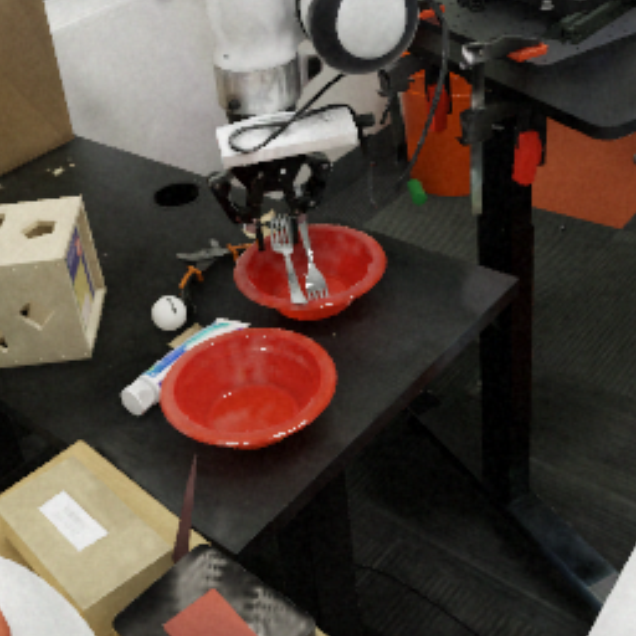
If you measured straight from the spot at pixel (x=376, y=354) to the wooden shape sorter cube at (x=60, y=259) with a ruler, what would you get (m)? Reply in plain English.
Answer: Estimated: 0.36m.
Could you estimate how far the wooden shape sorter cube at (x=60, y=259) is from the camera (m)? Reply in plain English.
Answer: Maybe 0.99m.
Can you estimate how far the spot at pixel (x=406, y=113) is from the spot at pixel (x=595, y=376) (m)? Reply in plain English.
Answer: Best guess: 1.00m.
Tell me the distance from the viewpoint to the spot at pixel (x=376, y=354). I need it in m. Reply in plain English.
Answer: Depth: 1.04m.
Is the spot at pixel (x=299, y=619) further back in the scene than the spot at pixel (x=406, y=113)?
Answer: no
